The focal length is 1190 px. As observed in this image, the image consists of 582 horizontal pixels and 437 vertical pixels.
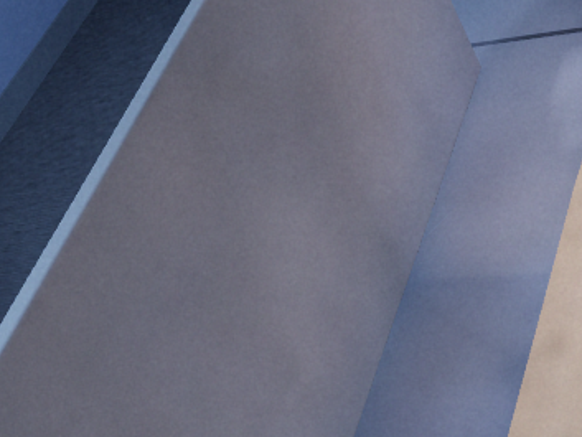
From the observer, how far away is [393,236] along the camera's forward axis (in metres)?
1.429

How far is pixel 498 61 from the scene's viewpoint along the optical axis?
1.685 m

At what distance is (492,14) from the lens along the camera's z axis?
1776mm

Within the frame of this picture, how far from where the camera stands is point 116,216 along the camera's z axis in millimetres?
1035

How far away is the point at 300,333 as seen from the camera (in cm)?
124.5

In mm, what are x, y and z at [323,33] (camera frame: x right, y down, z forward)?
(38, -201, 1341)

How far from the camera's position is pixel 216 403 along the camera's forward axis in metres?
1.119

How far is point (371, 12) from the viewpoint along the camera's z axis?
56.52 inches

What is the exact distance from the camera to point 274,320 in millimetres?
1209

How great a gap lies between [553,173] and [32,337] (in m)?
0.750

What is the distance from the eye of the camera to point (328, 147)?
52.23 inches

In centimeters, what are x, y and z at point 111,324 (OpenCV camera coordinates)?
(-14.6, 8.8, 101.6)

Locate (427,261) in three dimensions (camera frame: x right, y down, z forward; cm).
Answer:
(16.7, 5.2, 146.2)
